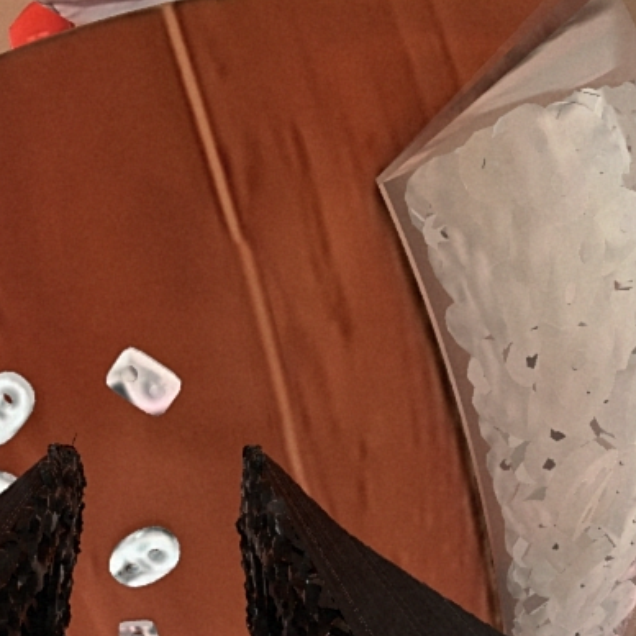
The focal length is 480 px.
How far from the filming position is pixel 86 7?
0.400 metres

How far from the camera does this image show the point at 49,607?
6.1 cm

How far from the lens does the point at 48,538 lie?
0.060m

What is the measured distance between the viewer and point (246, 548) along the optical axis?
0.276 ft

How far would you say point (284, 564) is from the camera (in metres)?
0.059

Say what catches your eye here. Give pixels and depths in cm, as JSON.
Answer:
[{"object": "loose white component", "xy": [153, 389], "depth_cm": 11.9}]

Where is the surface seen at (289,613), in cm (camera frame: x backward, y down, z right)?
(-5.6, 3.9, -0.2)

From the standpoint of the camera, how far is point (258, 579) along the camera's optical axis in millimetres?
75

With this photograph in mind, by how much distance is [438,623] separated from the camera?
42mm

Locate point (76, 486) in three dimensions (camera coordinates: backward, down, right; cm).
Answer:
(-8.1, 3.3, -4.6)

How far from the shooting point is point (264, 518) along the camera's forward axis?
0.234ft
